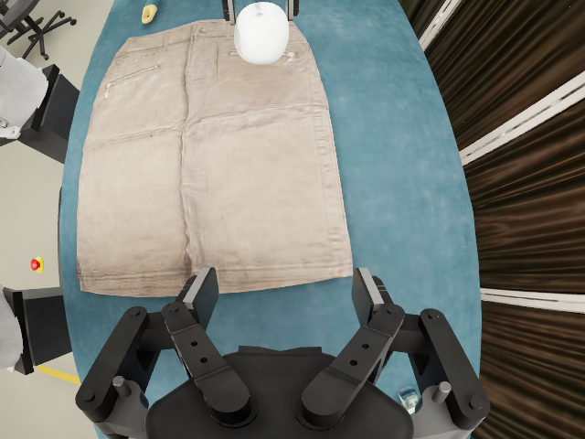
* **the tan skirt at (154, 141) observed depth:** 36.0cm.
* **the spot at (189, 89) observed depth:** 36.9cm.
* **the spot at (310, 209) observed depth:** 35.7cm.
* **the spot at (204, 335) observed depth:** 8.7cm.
